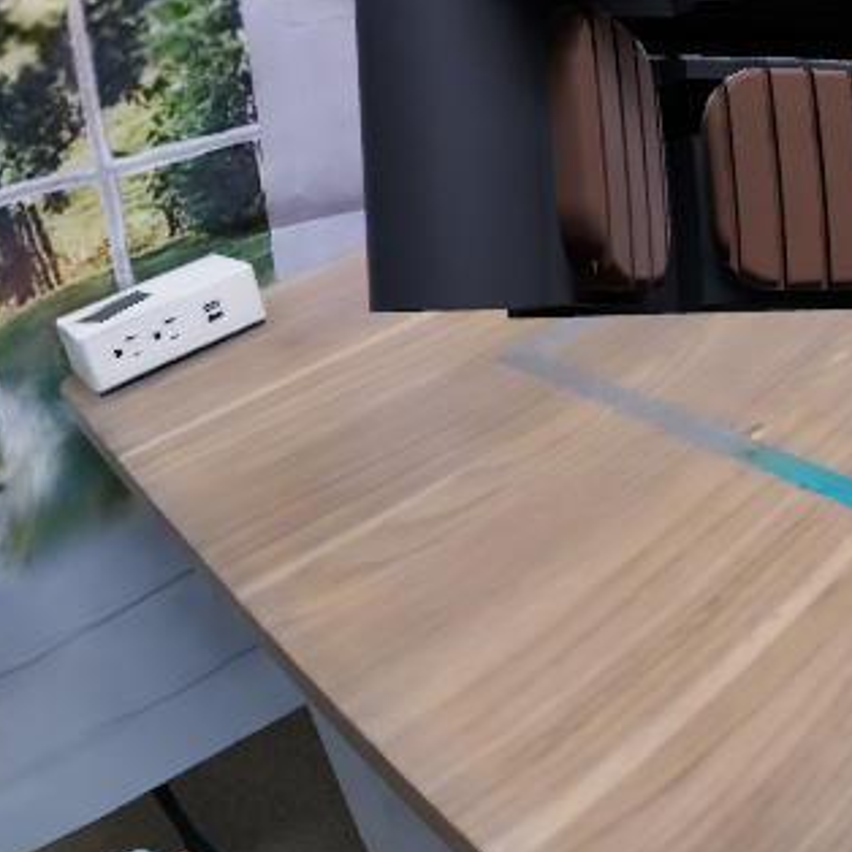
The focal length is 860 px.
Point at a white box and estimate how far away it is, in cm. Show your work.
Pixel: (226, 291)
Edge pixels: (70, 361), (256, 282)
Apparent span = sqrt((256 - 70)^2 + (361 - 282)^2) = 202 px
True span: about 14.7 cm
Distance = focal length * true span / apparent span = 860 * 14.7 / 202 = 62.6 cm
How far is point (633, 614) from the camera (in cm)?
30.2
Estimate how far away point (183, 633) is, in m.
0.790
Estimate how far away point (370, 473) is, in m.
0.428
